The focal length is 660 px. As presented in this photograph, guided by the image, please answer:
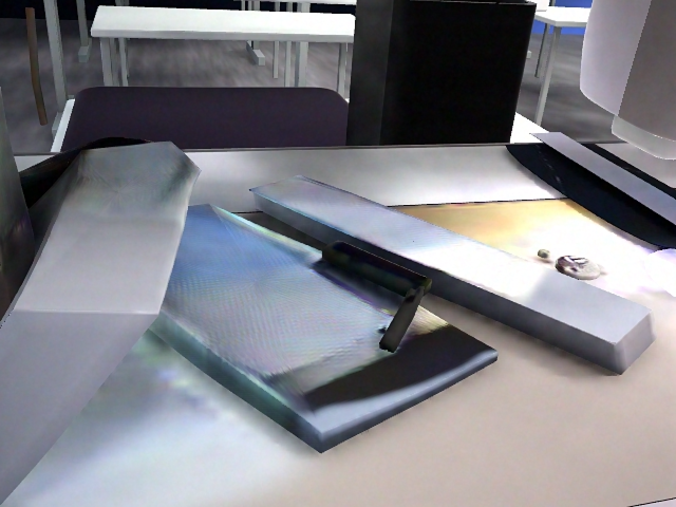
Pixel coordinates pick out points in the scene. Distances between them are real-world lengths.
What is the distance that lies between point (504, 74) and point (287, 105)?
0.573 meters

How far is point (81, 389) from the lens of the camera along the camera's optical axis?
0.133 meters

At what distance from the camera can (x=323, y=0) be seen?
120.2 cm

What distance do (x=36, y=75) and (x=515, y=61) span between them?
510 millimetres

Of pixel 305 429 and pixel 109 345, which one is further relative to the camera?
pixel 305 429

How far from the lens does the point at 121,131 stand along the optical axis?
0.957 metres

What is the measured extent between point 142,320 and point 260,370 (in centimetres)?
6.0

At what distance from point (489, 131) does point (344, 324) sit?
1.601 ft

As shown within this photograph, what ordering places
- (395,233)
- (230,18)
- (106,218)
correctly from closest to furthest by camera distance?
(106,218)
(395,233)
(230,18)

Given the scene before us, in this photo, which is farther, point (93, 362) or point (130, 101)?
point (130, 101)

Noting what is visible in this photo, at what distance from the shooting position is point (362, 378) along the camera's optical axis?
0.617 feet

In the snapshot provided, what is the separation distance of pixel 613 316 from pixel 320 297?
0.312 ft

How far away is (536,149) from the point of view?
39.5 centimetres

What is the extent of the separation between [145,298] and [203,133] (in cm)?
87.6

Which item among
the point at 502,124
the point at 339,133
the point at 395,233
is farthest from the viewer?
the point at 339,133

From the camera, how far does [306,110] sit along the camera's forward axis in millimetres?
1119

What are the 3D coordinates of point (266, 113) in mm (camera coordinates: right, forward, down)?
(-117, 1086, -229)

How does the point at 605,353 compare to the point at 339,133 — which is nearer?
the point at 605,353

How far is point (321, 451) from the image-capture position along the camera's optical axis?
16.9 centimetres

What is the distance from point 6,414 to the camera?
133mm

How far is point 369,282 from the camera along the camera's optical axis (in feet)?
0.774

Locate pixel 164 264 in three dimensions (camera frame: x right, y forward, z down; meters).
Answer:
(-0.038, 0.145, 0.002)

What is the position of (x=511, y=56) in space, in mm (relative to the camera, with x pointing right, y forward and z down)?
(163, 622, -185)
